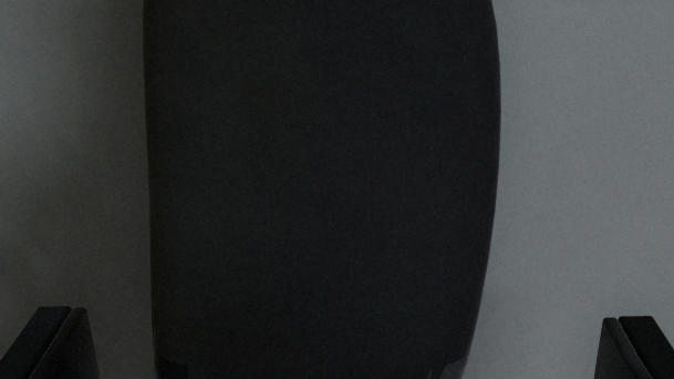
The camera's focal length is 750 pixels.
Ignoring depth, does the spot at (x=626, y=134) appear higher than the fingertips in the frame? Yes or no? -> yes
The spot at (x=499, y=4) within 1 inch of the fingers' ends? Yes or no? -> no
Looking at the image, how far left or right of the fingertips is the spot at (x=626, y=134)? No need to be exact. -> 2 inches right
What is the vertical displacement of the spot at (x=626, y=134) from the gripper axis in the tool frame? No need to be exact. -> 1 inch up
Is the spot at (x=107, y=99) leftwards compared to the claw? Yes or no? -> yes
